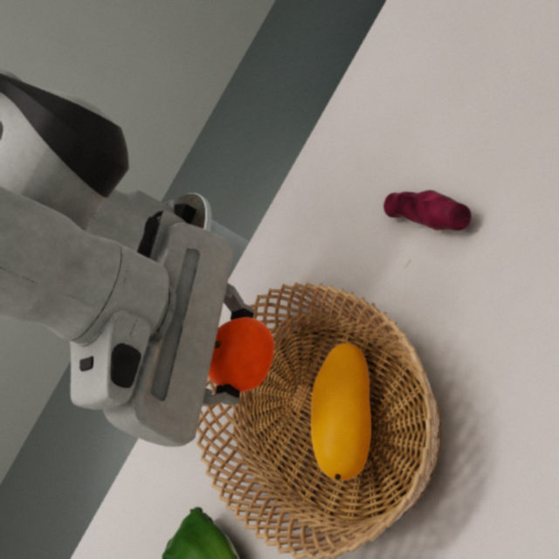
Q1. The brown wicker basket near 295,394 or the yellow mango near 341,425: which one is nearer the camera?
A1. the yellow mango

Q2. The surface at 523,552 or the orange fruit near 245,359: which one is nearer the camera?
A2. the surface at 523,552

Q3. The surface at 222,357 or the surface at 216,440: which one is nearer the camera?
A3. the surface at 222,357

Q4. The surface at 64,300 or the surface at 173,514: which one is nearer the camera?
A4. the surface at 64,300

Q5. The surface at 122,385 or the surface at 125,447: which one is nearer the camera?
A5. the surface at 122,385

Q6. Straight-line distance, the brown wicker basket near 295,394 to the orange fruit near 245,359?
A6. 3.9 in

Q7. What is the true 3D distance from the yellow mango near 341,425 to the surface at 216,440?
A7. 9.9 in

